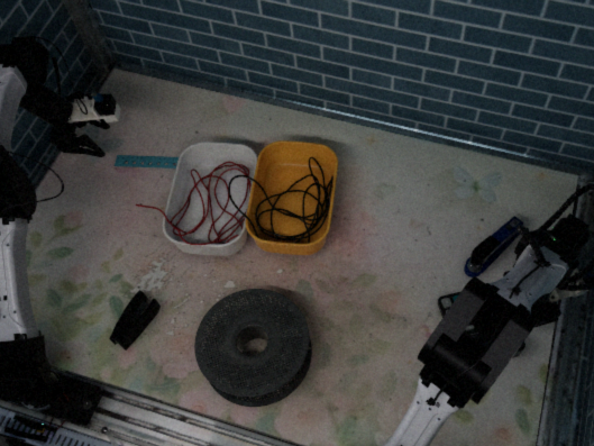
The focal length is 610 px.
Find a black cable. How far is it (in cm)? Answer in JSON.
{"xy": [317, 210], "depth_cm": 121.2}
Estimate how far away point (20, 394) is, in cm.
101.8
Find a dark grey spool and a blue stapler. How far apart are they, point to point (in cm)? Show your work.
Dark grey spool: pixel (240, 331), depth: about 108.0 cm
Blue stapler: pixel (472, 269), depth: about 118.8 cm
Difference across the image: about 44.2 cm
Depth difference = 118.8 - 108.0 = 10.8 cm
Straight-line distance = sqrt(difference across the image^2 + depth difference^2) = sqrt(44.2^2 + 10.8^2) = 45.5 cm
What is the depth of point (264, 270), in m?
1.207
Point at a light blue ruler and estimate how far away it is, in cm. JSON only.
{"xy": [128, 157], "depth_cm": 133.4}
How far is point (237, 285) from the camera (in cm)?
119.2
